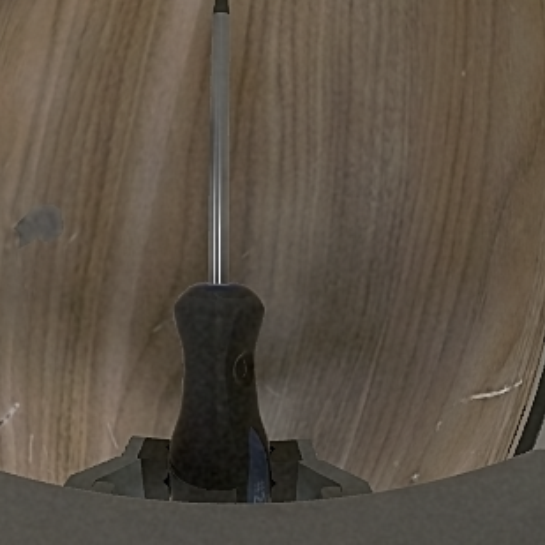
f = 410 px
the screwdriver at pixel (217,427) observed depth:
11.7 cm
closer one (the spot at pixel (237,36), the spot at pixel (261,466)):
the spot at pixel (261,466)
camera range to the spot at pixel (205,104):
15.6 cm
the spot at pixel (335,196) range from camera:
16.6 cm
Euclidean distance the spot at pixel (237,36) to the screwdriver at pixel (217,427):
15.1 cm
